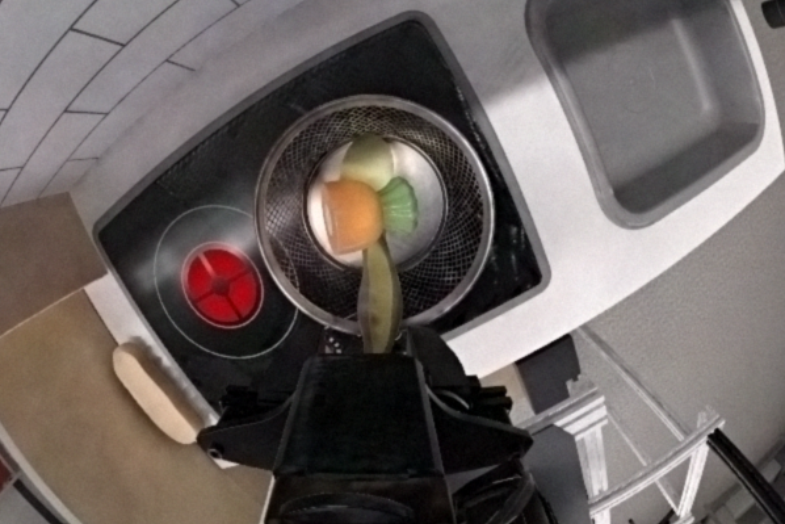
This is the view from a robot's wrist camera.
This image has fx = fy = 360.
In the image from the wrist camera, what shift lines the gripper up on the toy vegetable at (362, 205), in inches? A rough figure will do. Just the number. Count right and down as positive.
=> (0, -2)
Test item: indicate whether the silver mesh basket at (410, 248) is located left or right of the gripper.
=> right
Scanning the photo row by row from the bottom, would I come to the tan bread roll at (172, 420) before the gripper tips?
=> yes
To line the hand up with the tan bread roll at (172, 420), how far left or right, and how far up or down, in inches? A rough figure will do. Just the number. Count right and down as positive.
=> (-6, 4)
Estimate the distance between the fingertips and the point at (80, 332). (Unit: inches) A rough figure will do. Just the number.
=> 9
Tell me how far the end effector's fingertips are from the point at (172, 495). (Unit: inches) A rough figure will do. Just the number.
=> 9
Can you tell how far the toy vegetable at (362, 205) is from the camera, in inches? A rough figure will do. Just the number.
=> 6
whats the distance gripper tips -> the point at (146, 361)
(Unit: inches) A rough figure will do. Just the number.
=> 8
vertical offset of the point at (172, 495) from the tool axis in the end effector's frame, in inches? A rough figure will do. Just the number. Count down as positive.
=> 6
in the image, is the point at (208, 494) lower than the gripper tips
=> yes
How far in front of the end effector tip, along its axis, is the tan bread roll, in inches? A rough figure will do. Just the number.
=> 2
